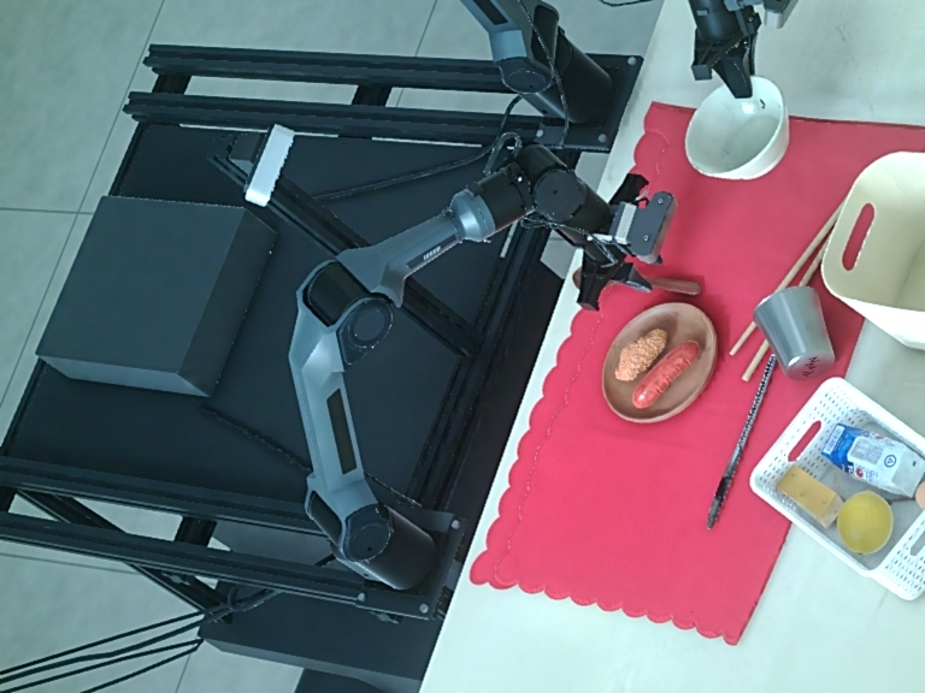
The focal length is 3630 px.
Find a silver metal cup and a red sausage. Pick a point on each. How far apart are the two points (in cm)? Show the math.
Silver metal cup: at (783, 317), depth: about 391.4 cm
Red sausage: at (641, 395), depth: about 402.6 cm
Difference across the image: about 17.1 cm
Depth difference = 402.6 - 391.4 = 11.2 cm
Distance = sqrt(difference across the image^2 + depth difference^2) = sqrt(17.1^2 + 11.2^2) = 20.4 cm
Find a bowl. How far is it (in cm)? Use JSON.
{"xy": [746, 132], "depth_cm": 407.5}
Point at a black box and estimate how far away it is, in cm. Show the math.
Location: (154, 320)
Edge pixels: (118, 384), (192, 203)
Size in the image = sqrt((192 - 118)^2 + (384 - 203)^2) = 196 px
True size: about 24.7 cm
Distance from the camera = focal length * true size / size in the image = 3630 * 24.7 / 196 = 457.5 cm
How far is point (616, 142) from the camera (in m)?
4.275
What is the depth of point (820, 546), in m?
3.839
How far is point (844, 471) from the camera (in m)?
3.821
